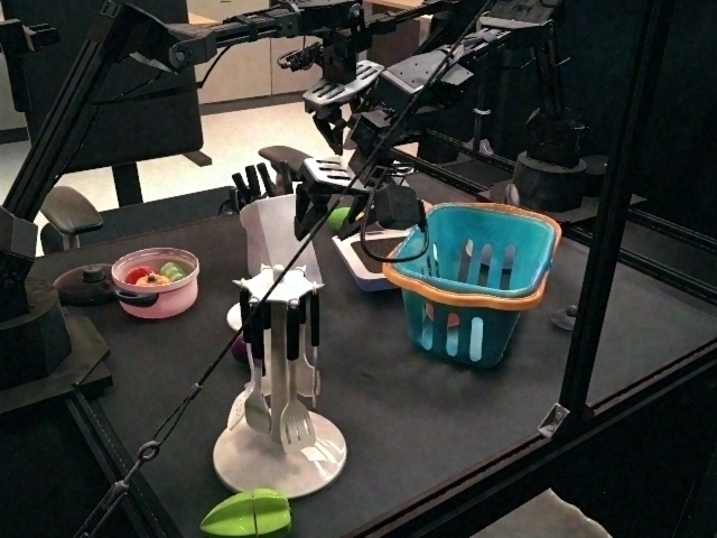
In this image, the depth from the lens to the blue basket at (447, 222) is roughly one hundred two centimetres.
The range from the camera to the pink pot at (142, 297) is ninety-two centimetres.
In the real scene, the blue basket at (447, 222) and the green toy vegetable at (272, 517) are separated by fifty-three centimetres, point to point.
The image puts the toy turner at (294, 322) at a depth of sixty-three centimetres.
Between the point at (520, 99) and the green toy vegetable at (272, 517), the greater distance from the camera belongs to the point at (520, 99).
